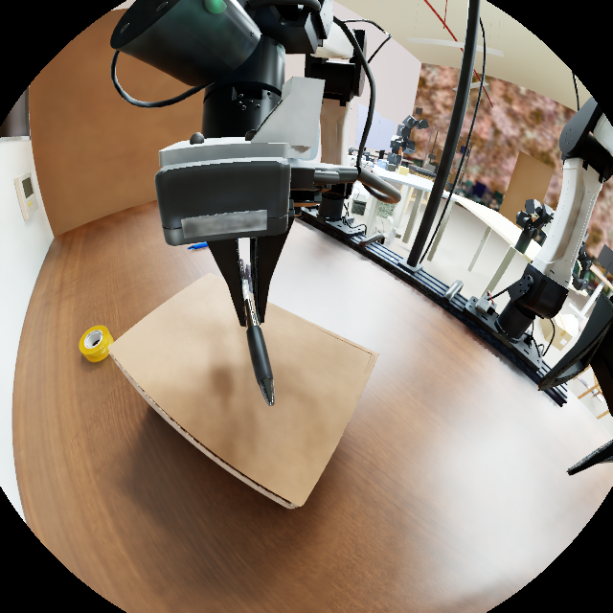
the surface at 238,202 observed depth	6.4cm
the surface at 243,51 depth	7.4cm
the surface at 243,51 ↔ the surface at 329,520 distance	34.7cm
